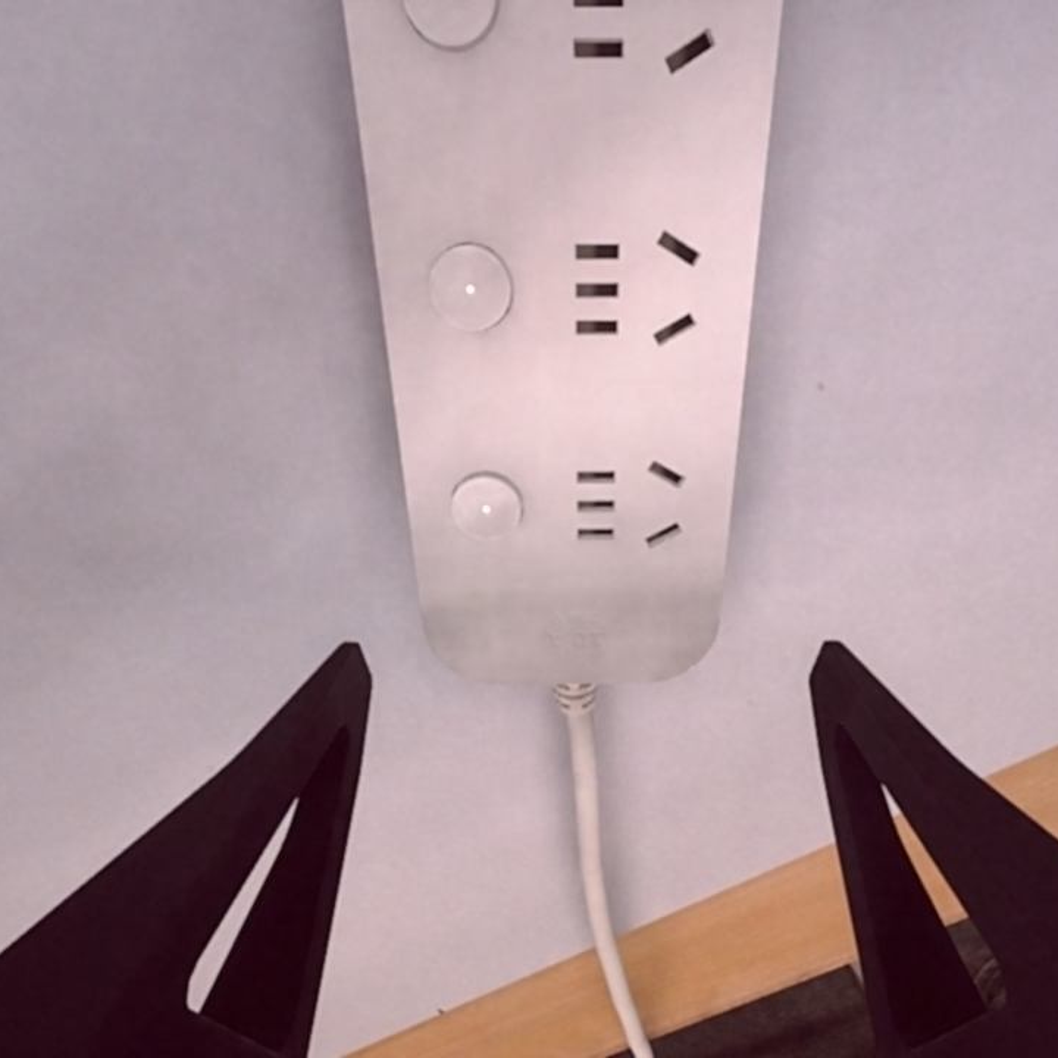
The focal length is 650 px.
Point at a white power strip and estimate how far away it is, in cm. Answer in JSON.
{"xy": [567, 498], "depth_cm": 13.4}
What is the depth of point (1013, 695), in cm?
19.7
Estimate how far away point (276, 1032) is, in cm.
10.1
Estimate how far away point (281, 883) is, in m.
0.110
